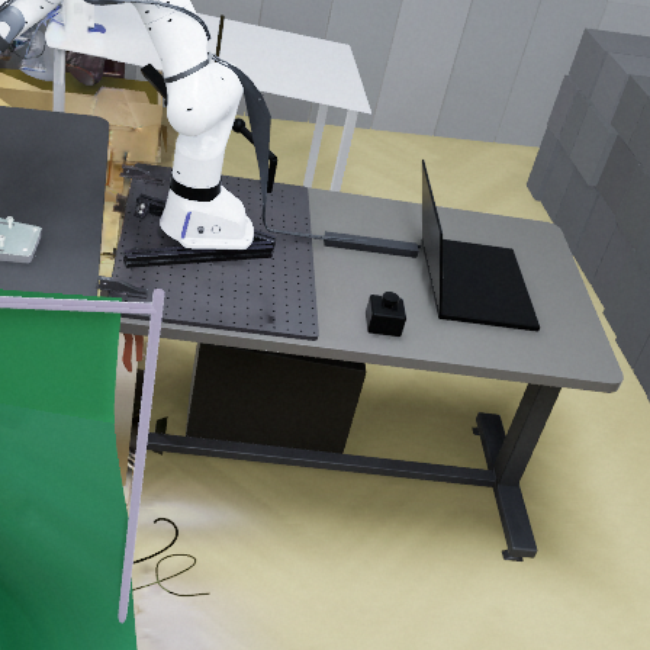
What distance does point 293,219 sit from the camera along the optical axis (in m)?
2.592

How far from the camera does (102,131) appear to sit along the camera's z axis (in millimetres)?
2816

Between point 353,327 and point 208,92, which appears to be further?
point 353,327

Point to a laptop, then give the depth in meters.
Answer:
(489,272), 2.566 meters

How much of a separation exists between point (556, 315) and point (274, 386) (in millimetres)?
794

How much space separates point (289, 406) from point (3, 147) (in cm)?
105.1

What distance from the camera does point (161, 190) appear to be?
8.460ft

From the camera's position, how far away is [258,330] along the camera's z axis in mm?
2202

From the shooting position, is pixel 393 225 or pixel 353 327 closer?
pixel 353 327

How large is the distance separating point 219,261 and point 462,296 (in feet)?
1.948

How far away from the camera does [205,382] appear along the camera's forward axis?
2792 mm

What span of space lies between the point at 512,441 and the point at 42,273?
4.634 ft

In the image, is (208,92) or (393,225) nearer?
(208,92)

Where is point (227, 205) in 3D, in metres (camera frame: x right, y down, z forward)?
(-0.227, -0.278, 2.324)

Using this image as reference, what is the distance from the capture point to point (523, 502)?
9.576ft

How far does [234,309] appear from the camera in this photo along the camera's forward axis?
2.242 metres

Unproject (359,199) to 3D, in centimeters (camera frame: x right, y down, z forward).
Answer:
(9.3, -34.5, 276.5)

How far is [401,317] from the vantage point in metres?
2.266
